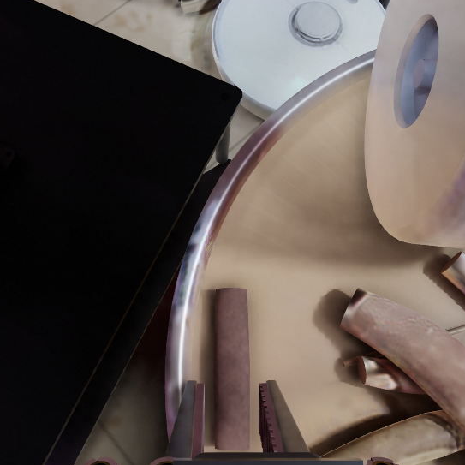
[request] Based on this photo, what's the distance between the brown cylinder at pixel 235,413 and the thick reddish-brown cylinder at pixel 436,374?
[reply] 9.0cm
[request] Could you tell me how long the brown cylinder at pixel 235,413 is in the real world?
[reply] 7.4cm
[request] What's the depth of the thick reddish-brown cylinder at pixel 436,374 in this frame?
[reply] 20.7cm
[request] camera to the brown cylinder at pixel 235,413 distance pls
[reply] 21.8cm
[request] Wider than 4cm? I mean the brown cylinder at pixel 235,413.
[reply] no
